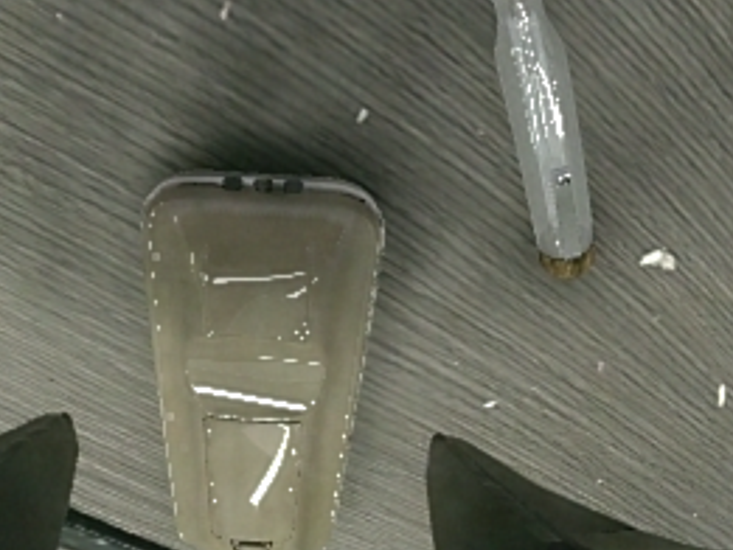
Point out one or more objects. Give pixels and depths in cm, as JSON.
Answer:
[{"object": "beige remote", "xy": [228, 298], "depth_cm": 14.1}, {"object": "screwdriver", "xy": [549, 161], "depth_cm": 13.6}, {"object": "beige battery cover", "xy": [262, 455], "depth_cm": 16.9}]

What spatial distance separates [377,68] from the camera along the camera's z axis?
0.14 m

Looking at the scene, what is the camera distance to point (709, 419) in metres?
0.21

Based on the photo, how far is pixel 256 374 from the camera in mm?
158

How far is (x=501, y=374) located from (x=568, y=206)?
0.06m

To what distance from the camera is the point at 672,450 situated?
0.22m

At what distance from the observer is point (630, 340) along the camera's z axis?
0.18m

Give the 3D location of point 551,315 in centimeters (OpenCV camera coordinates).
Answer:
(4.8, 1.0, 17.8)

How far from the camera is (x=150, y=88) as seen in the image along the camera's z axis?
13.5 cm

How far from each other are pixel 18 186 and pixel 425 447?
135mm

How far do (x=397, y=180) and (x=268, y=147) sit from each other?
1.12 inches

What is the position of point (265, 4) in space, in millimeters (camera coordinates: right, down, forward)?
(-18, -51, 127)

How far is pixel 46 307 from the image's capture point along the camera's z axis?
0.17 m

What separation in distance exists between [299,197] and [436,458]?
0.192ft

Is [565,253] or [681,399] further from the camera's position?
[681,399]

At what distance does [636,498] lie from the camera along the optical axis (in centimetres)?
23.2

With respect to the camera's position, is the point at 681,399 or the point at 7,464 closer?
the point at 7,464
